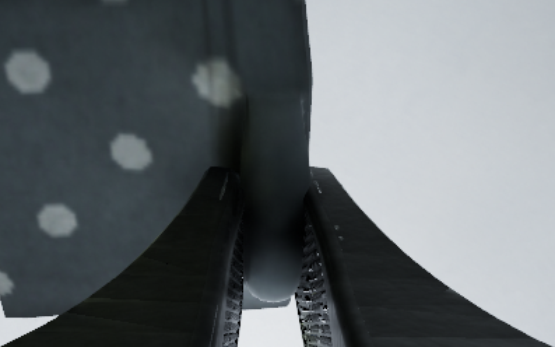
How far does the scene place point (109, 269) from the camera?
144 mm

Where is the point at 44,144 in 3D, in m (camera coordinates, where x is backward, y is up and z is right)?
(-0.126, 0.006, -0.049)

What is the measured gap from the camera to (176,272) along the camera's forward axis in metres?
0.080

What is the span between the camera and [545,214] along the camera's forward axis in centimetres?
46.2

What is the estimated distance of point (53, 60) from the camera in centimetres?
11.7

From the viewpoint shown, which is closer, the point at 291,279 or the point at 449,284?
the point at 291,279

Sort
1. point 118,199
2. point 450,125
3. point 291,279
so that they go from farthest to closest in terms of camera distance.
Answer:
1. point 450,125
2. point 118,199
3. point 291,279

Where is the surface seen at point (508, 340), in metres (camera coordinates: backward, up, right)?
(-0.064, -0.017, 0.024)

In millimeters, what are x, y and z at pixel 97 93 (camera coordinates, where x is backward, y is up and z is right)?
(-120, 16, -36)

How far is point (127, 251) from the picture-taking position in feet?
0.463

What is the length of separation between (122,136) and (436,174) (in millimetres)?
388

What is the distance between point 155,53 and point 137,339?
6.7cm

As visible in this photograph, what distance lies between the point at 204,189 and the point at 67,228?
4.9 centimetres

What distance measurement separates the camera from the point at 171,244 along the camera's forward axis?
88 mm

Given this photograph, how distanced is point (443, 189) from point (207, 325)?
436 mm

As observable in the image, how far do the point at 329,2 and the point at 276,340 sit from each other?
29.5 centimetres

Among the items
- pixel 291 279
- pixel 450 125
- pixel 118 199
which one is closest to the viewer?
pixel 291 279

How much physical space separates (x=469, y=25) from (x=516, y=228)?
15.7cm

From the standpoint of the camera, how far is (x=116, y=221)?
0.449 feet

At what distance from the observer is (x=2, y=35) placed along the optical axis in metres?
0.113

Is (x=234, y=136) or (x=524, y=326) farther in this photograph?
(x=524, y=326)

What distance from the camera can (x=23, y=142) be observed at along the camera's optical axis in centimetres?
12.5

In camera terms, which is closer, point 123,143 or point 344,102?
point 123,143
